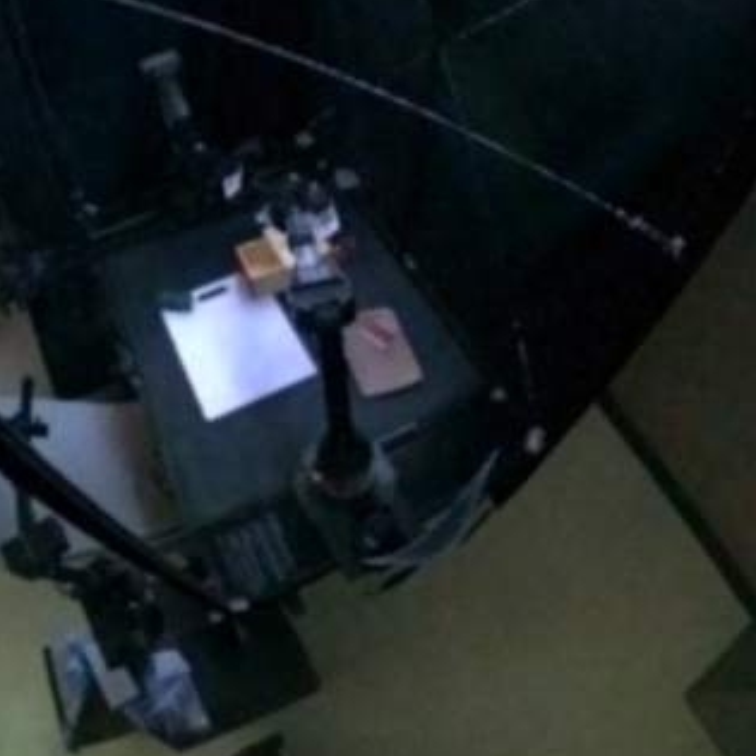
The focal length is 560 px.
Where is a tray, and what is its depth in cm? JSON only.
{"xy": [363, 356], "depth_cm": 132.0}
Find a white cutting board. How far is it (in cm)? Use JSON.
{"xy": [222, 354], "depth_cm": 129.3}
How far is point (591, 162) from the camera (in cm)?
77.5
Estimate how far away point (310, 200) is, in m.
1.12
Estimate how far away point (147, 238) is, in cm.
149.4
